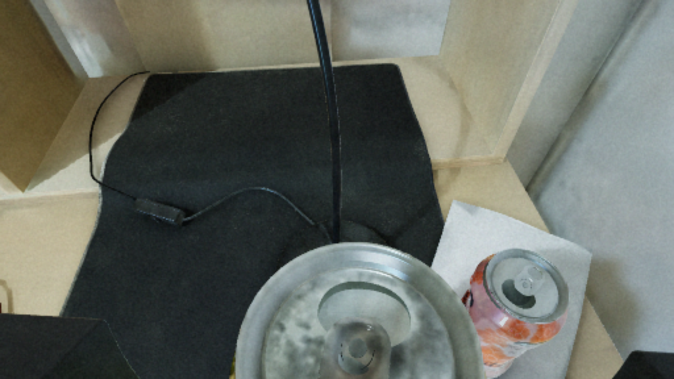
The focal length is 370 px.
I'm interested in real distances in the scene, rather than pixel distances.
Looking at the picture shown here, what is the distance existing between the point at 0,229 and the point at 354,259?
516mm

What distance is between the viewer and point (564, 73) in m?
0.744

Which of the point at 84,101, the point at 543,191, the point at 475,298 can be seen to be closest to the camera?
the point at 475,298

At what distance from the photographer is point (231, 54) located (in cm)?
59.4

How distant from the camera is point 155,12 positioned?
53.4 centimetres

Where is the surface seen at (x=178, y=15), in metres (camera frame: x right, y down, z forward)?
(-0.231, -0.254, 0.540)

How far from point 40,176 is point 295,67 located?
1.253 ft

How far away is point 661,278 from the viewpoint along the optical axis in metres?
0.655

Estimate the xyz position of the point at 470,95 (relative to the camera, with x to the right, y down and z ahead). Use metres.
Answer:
(0.190, -0.134, 0.526)

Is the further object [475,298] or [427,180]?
[427,180]

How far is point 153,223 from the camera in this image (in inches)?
16.91

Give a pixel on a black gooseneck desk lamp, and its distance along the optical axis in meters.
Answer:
[329, 228], 0.401 meters

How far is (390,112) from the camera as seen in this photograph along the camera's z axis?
528 mm

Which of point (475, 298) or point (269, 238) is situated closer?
point (475, 298)

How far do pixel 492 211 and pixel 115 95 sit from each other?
56.4 cm

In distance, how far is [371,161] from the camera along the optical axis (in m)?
0.467

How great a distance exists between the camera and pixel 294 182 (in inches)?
17.88

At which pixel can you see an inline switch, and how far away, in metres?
(169,215), 0.412 metres

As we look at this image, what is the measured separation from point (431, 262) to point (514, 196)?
0.494ft
